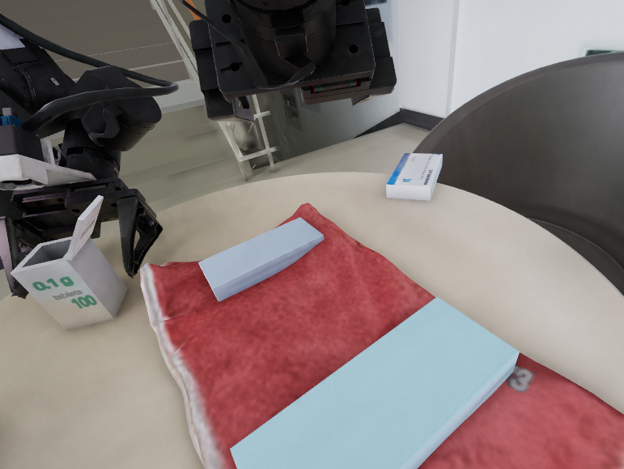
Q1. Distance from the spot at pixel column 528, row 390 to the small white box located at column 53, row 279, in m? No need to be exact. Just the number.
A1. 0.36

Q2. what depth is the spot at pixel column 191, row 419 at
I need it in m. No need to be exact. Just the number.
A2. 0.21

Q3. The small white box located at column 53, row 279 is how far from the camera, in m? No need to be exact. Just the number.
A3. 0.28

